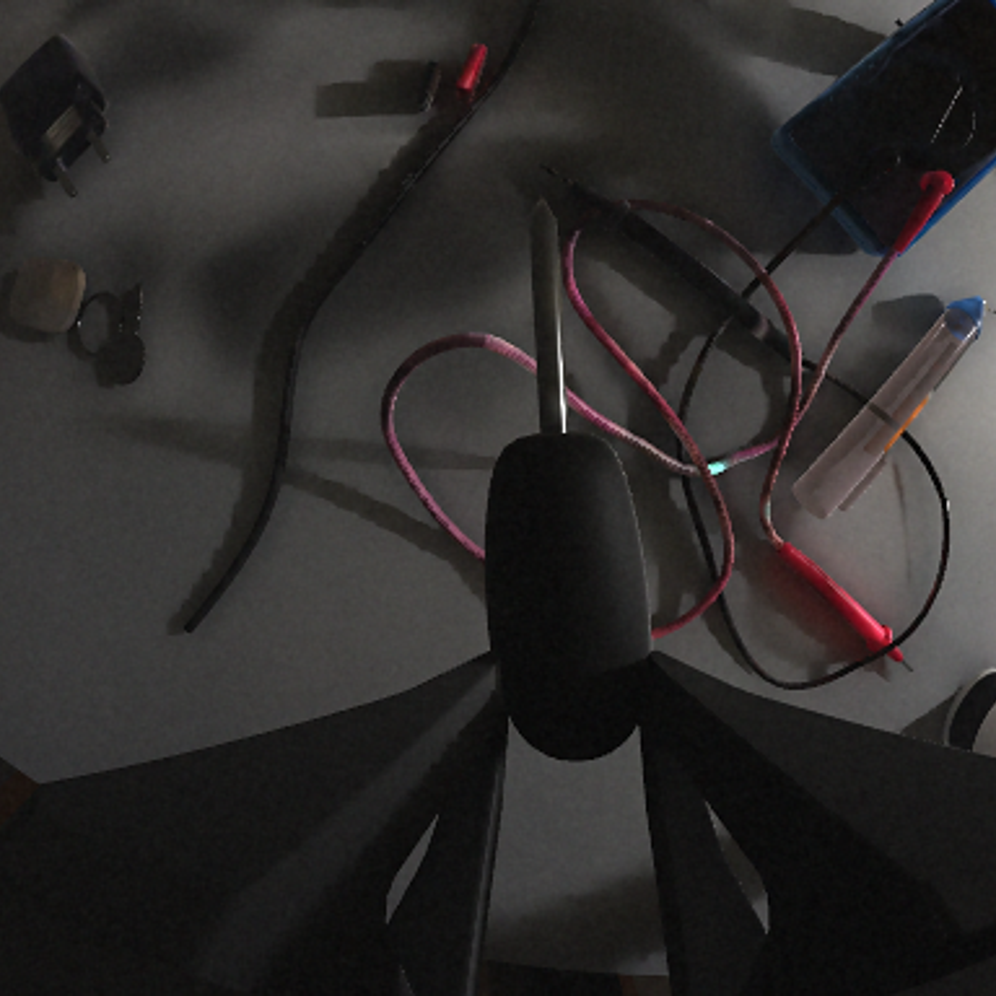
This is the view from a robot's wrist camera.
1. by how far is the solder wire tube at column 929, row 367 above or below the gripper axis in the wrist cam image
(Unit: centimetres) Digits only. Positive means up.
6
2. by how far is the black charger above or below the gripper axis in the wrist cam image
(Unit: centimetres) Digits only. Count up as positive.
17
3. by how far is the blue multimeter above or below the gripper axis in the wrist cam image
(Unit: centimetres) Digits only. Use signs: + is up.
15
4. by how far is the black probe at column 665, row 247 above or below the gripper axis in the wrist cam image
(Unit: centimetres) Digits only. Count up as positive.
9
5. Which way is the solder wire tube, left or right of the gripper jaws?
right
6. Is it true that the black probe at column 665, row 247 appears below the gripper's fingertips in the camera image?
no
